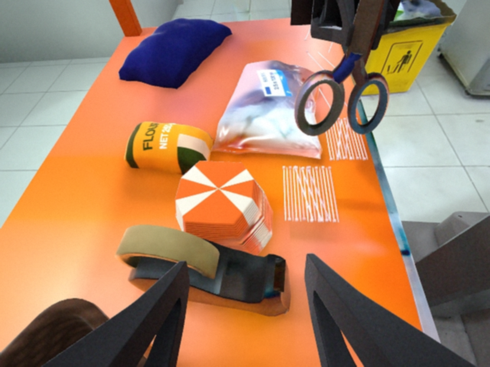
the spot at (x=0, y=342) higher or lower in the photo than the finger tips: lower
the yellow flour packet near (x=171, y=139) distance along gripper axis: 12 inches
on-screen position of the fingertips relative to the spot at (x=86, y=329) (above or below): above
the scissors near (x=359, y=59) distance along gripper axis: 5 inches
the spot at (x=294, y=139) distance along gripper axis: 13 inches
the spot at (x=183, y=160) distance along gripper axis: 12 inches
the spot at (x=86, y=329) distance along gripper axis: 2 inches
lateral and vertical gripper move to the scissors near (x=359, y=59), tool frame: 3 inches to the right, 3 inches up
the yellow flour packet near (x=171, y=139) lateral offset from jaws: 5 inches to the left
